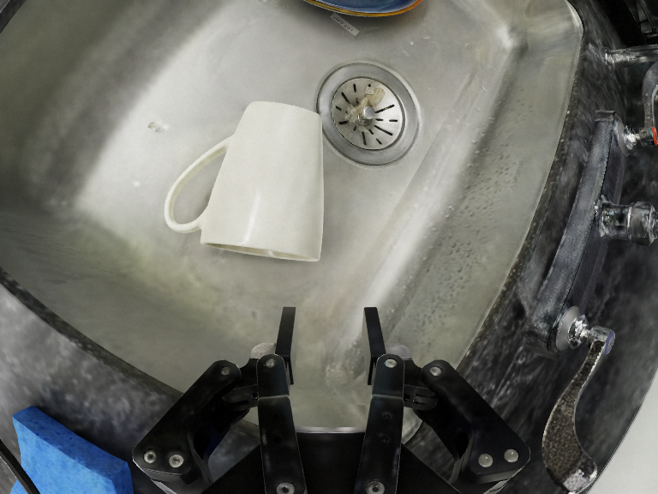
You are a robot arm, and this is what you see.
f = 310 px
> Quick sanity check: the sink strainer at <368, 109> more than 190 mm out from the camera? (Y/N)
Y.
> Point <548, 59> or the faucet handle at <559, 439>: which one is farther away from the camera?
Point <548, 59>.
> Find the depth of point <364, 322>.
Approximately 156 mm.
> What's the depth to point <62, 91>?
Approximately 187 mm.
